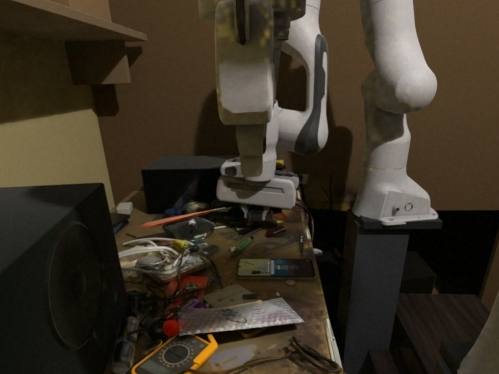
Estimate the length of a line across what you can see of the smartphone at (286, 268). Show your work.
Actual span ≈ 16.3 cm
Edges: (237, 268), (314, 268)
Span in pixels = 314 − 237 = 77 px
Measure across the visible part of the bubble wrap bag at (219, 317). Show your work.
Actual span ≈ 19.3 cm
Edges: (178, 322), (292, 310)
Span in pixels = √((292 − 178)² + (322 − 310)²) = 115 px
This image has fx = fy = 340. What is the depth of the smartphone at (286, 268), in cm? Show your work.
Depth = focal length × actual span ÷ span in pixels = 340 × 16.3 ÷ 77 = 72.0 cm
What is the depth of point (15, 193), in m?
0.489
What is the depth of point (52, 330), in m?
0.351
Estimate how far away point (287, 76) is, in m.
1.109
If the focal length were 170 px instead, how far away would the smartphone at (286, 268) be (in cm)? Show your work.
Depth = focal length × actual span ÷ span in pixels = 170 × 16.3 ÷ 77 = 36.0 cm
